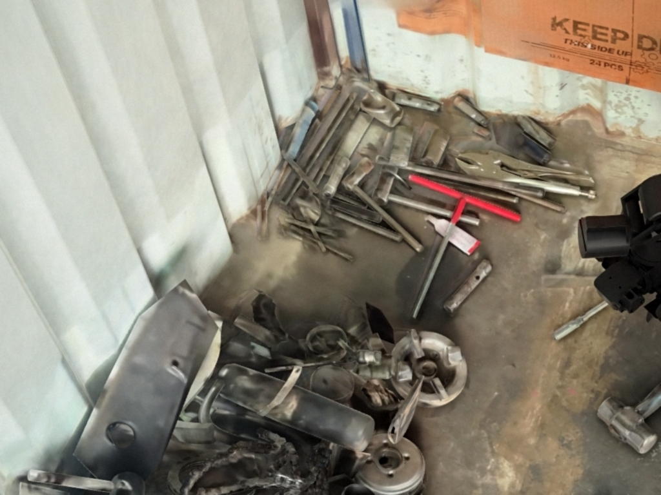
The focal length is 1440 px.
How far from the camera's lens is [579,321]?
7.096 ft

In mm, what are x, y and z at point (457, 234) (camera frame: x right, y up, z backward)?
(202, 20, -2279)

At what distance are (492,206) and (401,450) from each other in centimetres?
45.5

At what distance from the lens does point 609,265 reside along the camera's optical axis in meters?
2.08

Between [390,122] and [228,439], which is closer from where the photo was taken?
[228,439]

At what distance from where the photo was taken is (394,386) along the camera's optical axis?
210.7 cm

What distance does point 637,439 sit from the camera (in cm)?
202.5

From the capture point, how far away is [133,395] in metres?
2.00

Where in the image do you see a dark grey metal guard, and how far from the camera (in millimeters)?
[141, 377], 2013 millimeters

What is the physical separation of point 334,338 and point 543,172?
44.3 centimetres

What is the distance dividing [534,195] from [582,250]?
0.34 metres

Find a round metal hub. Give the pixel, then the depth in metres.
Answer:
(448, 363), 2.127 metres

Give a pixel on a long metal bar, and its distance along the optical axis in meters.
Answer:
(313, 157), 2.399 meters

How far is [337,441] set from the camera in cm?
202.4

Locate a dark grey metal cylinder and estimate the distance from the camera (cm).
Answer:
(359,433), 200.6 cm

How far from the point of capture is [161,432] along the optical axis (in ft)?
6.53

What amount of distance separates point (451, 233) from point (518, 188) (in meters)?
0.13

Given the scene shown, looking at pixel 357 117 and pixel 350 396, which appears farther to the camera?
pixel 357 117

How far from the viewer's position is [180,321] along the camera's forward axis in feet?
6.77

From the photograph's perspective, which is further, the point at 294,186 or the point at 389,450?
the point at 294,186

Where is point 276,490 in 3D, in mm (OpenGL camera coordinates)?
(-74, -335, -1989)
